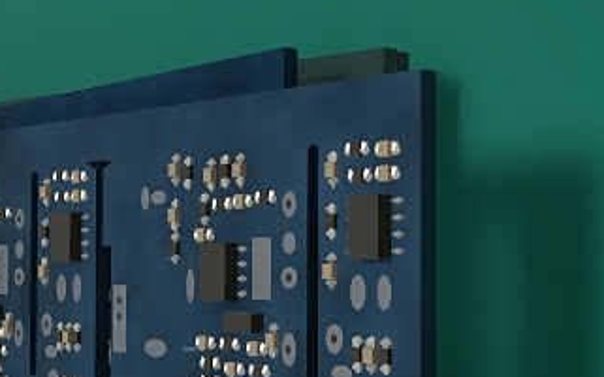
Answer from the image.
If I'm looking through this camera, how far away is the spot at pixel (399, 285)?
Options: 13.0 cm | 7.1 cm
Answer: 13.0 cm
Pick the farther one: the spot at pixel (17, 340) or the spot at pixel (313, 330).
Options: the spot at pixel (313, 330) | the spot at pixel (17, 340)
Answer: the spot at pixel (17, 340)
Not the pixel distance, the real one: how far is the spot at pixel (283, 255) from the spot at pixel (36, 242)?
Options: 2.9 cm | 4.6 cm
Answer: 4.6 cm
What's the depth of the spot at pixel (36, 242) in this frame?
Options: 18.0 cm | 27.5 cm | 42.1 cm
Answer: 18.0 cm
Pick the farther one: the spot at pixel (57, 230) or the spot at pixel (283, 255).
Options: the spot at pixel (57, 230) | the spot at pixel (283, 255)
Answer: the spot at pixel (57, 230)
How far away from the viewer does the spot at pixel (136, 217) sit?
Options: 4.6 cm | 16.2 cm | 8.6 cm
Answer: 16.2 cm
